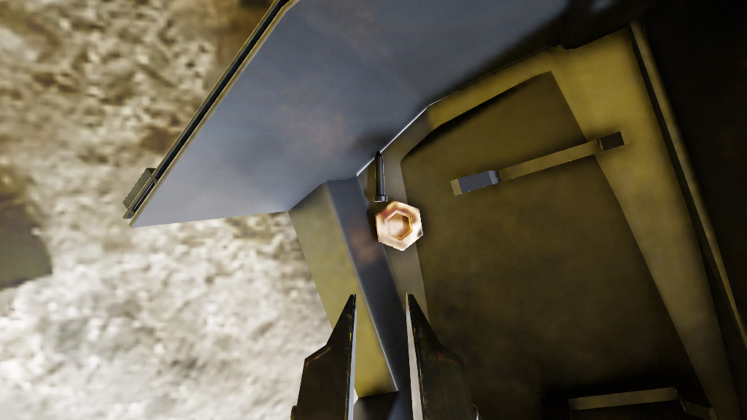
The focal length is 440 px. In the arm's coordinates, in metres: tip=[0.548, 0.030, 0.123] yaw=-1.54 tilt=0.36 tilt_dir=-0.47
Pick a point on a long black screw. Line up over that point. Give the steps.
Long black screw: pixel (378, 196)
Going straight down, the gripper lands at: (351, 237)
Gap right in the image ~ 0.016 m
Gap up in the image ~ 0.019 m
Image right, in the arm's axes = (cos(yaw), sin(yaw)) = (cos(-1.54), sin(-1.54)) = (0.031, -1.000)
Image up, in the arm's axes = (-sin(yaw), cos(yaw)) = (1.000, 0.031)
Move = gap right * image right + gap up * image up = 0.016 * (0.031, -1.000) + 0.019 * (1.000, 0.031) = (0.019, -0.015) m
New position = tip + move = (0.548, 0.030) + (0.019, -0.015) = (0.567, 0.015) m
Distance to move = sqrt(0.019**2 + (-0.015)**2) = 0.024 m
Lined up before moving (within 0.02 m)? 0.024 >= 0.02, so no
